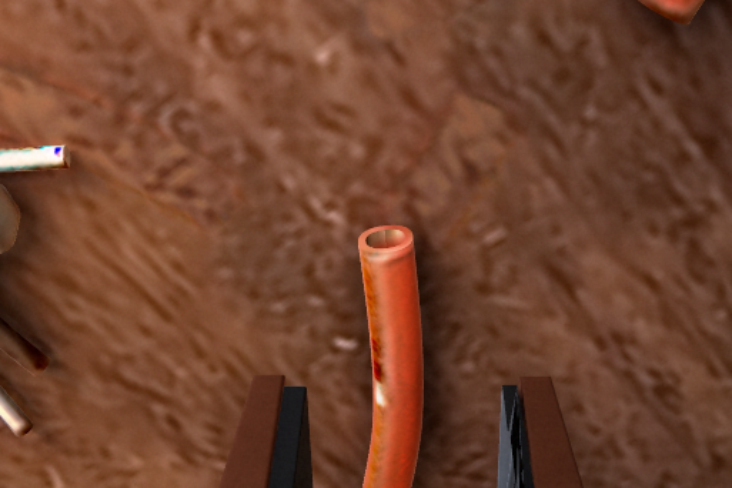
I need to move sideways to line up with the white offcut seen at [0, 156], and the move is 0.055 meters left.
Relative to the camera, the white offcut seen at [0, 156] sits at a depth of 0.151 meters.
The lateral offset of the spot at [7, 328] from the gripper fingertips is 0.060 meters left.
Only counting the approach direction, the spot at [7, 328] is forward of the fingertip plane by 0.019 meters.
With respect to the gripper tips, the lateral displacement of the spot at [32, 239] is 0.055 meters left.
